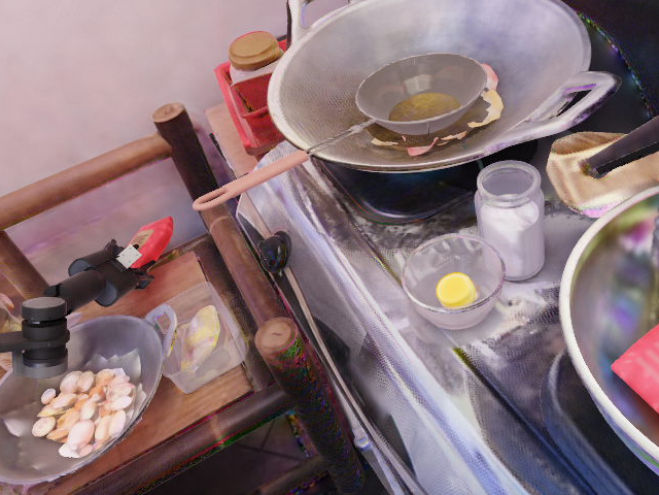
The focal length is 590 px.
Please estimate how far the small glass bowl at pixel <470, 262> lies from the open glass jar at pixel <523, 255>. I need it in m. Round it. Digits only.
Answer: 0.05
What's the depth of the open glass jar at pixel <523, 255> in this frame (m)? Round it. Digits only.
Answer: 0.49
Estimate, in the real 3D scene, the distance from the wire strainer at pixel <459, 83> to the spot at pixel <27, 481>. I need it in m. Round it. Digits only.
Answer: 0.80
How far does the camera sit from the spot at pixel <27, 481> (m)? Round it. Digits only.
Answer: 0.85
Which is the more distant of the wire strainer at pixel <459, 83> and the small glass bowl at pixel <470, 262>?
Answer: wire strainer
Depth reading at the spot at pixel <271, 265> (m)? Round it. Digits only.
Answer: 0.68
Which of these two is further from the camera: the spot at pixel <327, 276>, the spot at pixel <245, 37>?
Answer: spot at pixel <245, 37>
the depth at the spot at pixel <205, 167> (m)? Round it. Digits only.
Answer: 1.17
